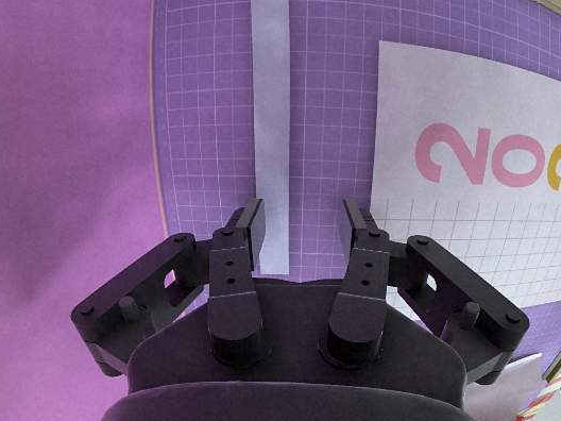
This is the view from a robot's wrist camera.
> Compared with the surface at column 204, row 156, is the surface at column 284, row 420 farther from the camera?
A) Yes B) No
B
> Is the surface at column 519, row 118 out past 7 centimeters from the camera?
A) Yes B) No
A
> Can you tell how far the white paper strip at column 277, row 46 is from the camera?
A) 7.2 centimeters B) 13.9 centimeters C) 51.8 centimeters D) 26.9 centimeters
B
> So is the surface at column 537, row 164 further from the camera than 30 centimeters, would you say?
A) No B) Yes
A
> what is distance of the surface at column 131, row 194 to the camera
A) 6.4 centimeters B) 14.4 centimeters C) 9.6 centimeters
B
